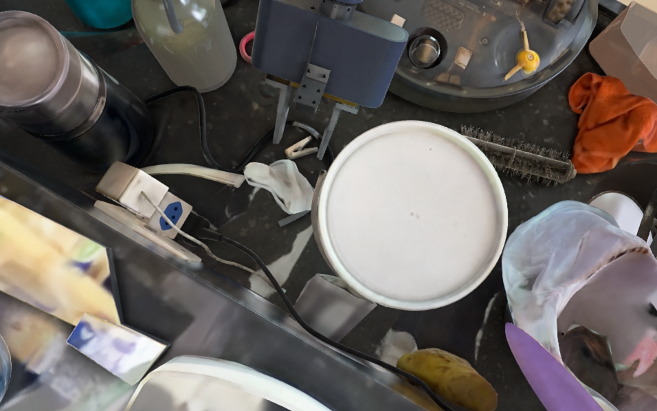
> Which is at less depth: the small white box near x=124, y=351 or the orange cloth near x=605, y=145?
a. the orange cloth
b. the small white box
b
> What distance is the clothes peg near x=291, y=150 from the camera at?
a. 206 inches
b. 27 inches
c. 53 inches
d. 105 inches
b
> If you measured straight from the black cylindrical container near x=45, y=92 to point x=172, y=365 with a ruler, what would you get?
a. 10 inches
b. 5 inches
a
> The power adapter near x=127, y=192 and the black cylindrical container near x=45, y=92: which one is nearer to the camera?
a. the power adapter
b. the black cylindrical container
b
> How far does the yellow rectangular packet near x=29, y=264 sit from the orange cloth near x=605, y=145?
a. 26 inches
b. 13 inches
a
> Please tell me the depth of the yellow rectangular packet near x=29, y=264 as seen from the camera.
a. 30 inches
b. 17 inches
b
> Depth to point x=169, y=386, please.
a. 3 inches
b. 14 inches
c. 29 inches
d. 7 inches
b
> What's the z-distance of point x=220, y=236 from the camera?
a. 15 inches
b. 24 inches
b
